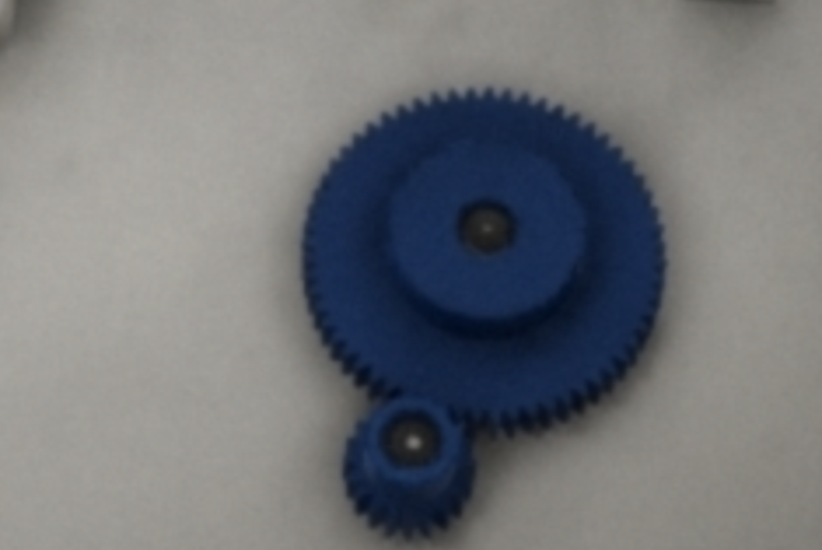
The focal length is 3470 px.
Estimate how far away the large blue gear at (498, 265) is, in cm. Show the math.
True size ≈ 6.3 cm
Edges: (311, 193), (653, 325)
Size in pixels = √((653 − 311)² + (325 − 193)²) = 367 px
Depth = focal length × true size ÷ size in pixels = 3470 × 6.3 ÷ 367 = 59.6 cm
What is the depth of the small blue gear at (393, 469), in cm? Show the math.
True size ≈ 2.2 cm
Edges: (342, 469), (474, 469)
Size in pixels = 474 − 342 = 132 px
Depth = focal length × true size ÷ size in pixels = 3470 × 2.2 ÷ 132 = 57.8 cm
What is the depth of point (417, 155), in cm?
61.0
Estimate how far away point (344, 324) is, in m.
0.597
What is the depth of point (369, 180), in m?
0.608
